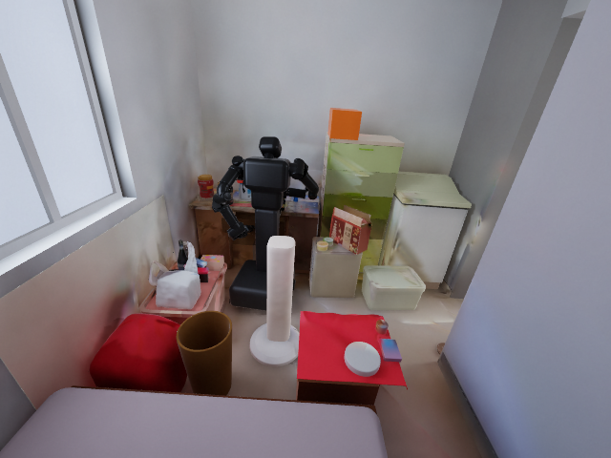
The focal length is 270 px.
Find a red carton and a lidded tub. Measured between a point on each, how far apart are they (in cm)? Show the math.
Red carton: pixel (345, 218), depth ~ 220.0 cm
Lidded tub: pixel (392, 286), depth ~ 219.9 cm
Offset across the image ~ 68.8 cm
Depth offset = 220.0 - 219.9 = 0.1 cm
Straight-line distance = sqrt(offset across the image**2 + depth offset**2) = sqrt(68.8**2 + 0.1**2) = 68.8 cm
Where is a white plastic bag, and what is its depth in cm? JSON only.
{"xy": [181, 293], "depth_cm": 166.5}
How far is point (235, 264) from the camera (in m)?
2.773
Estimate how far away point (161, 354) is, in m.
1.382
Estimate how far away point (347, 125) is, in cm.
207.1
